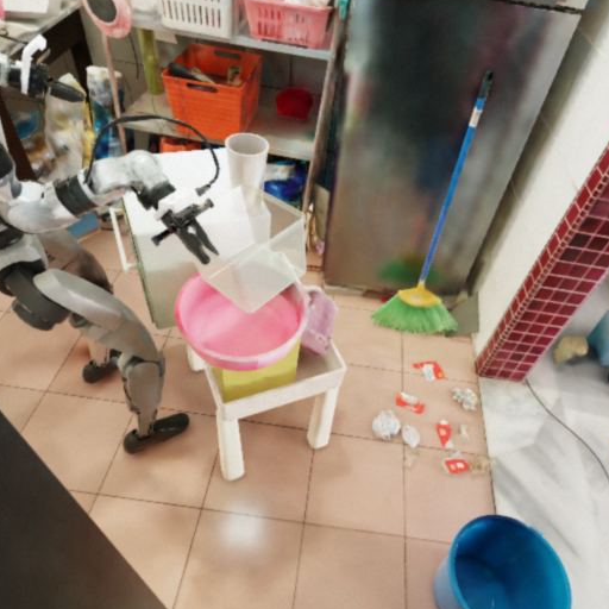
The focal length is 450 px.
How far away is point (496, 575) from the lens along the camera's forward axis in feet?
3.90

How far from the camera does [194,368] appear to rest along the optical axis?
1.60 metres

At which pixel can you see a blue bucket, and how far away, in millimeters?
[504, 554], 1138 millimeters

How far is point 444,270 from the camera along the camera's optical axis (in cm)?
175.5

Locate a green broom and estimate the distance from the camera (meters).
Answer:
(418, 308), 1.740 meters

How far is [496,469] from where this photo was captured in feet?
4.62

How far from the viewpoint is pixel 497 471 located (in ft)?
4.61

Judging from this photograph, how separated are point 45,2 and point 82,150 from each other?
49.6 centimetres

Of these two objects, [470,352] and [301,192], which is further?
[301,192]

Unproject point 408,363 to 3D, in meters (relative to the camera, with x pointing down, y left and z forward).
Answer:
(0.235, -0.413, 1.704)

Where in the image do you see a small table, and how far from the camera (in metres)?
(327, 369), 1.254 metres

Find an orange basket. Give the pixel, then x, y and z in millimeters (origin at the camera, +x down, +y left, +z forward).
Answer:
(219,106), at (-710, 298, 1686)

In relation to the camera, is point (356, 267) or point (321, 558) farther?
point (356, 267)

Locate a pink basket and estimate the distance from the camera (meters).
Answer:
[299, 2], 1.463 meters

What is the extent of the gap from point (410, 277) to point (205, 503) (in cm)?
112.6

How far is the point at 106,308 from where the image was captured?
0.98 meters

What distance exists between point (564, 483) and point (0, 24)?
2381 mm

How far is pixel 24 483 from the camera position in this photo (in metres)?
0.34

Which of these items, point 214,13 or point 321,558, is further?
point 214,13

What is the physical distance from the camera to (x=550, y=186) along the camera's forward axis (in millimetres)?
1350

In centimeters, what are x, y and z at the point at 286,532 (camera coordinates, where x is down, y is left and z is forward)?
(65.8, 4.8, 124.8)

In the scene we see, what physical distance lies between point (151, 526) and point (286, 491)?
0.38 meters
